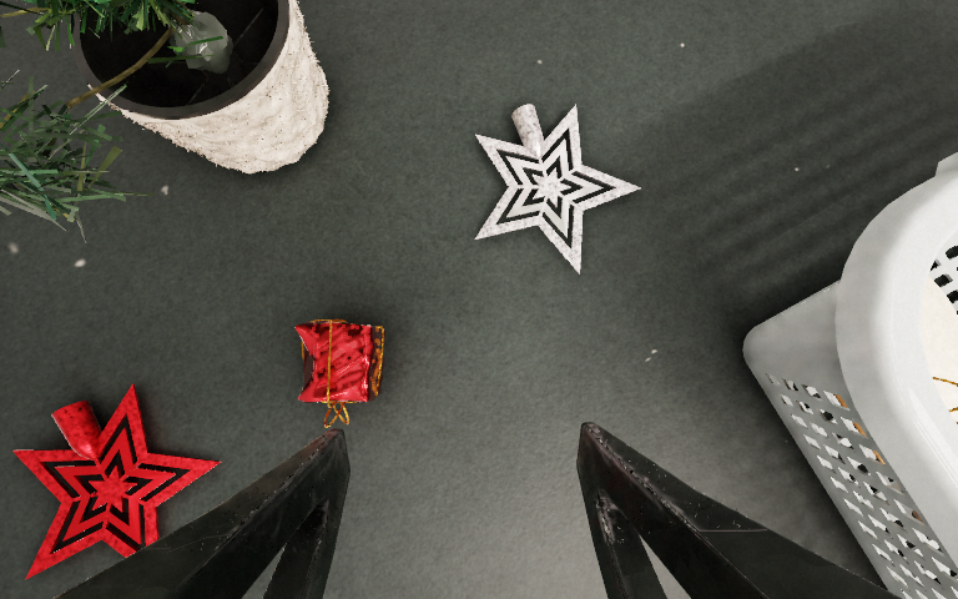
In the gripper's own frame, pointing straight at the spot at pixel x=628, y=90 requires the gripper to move up.
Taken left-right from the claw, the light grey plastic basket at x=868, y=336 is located 103 millimetres right.
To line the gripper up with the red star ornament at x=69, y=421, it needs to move 189 millimetres left.
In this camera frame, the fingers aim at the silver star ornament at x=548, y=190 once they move up.
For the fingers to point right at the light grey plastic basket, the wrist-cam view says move up.
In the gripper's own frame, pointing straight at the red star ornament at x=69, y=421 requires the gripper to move down.
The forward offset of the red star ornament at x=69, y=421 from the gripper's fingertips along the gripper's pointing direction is 81 millimetres.
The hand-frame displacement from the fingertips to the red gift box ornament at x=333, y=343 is 56 millimetres left, 11 millimetres down and 75 millimetres forward.
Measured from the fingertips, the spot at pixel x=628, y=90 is 223 millimetres away.
